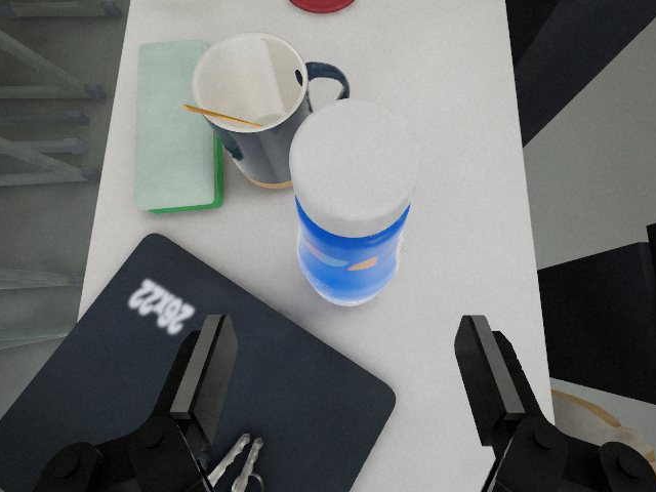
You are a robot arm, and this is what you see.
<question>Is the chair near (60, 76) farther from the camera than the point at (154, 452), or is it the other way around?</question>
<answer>I think the chair near (60, 76).</answer>
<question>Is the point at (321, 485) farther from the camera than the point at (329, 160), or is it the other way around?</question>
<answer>I think the point at (321, 485).</answer>
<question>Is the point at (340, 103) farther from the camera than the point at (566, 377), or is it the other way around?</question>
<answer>I think the point at (566, 377).</answer>
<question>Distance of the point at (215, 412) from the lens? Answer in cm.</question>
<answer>11.6 centimetres, roughly.</answer>
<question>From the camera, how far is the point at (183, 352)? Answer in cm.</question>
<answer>Estimated at 11.9 centimetres.</answer>
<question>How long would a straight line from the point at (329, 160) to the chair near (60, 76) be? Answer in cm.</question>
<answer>146.2 centimetres</answer>
